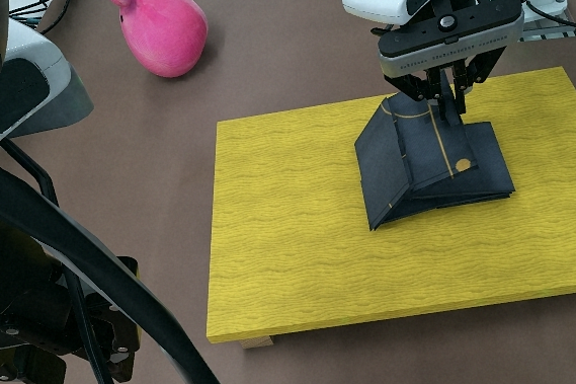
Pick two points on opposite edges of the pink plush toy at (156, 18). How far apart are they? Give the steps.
Real size ≈ 14.7 cm
Edges: (123, 33), (194, 2)
Size in pixels = √((194 − 123)² + (33 − 2)²) = 77 px
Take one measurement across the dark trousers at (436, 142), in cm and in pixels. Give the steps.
Real size ≈ 18.8 cm
Edges: (358, 162), (493, 129)
Size in pixels = √((493 − 358)² + (162 − 129)²) = 139 px
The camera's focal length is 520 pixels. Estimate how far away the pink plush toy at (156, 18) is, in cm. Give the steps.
Depth = focal length × real size / size in pixels = 520 × 14.7 / 77 = 99.3 cm
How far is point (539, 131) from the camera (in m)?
0.71
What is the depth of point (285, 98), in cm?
96.4
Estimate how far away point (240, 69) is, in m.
1.03
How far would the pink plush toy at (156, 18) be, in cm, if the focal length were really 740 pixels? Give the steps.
Depth = focal length × real size / size in pixels = 740 × 14.7 / 77 = 141.3 cm
